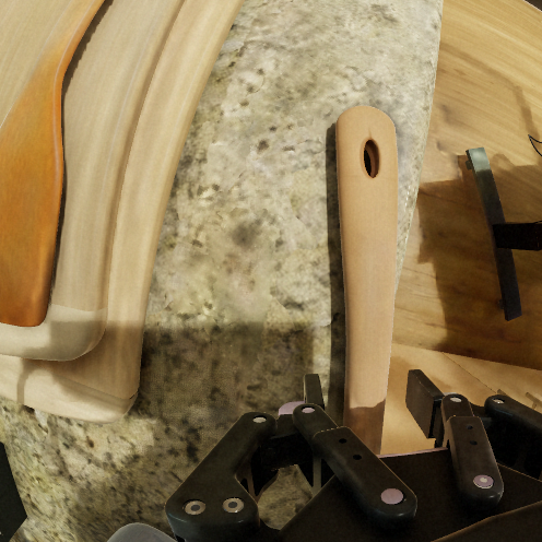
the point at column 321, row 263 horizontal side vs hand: left
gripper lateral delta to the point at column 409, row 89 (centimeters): right: 3
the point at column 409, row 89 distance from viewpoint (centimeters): 14
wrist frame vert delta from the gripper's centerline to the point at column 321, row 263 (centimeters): up: 6
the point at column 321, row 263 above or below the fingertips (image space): above
